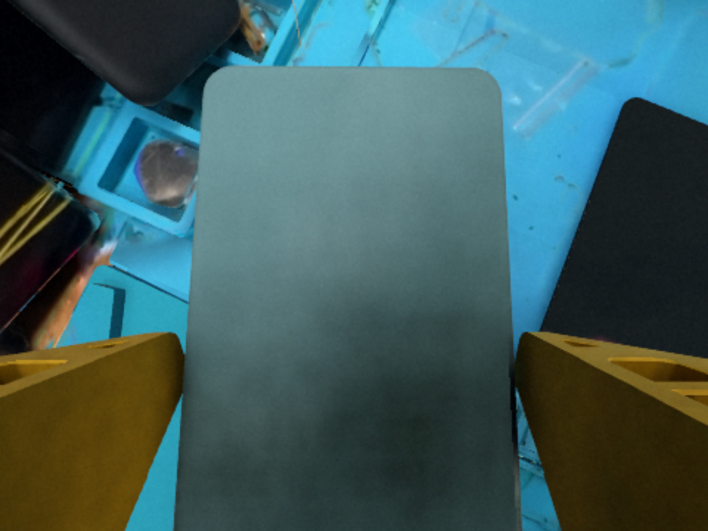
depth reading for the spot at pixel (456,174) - 0.075m
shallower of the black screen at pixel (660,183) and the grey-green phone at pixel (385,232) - the grey-green phone
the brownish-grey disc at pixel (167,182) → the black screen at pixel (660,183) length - 0.225m
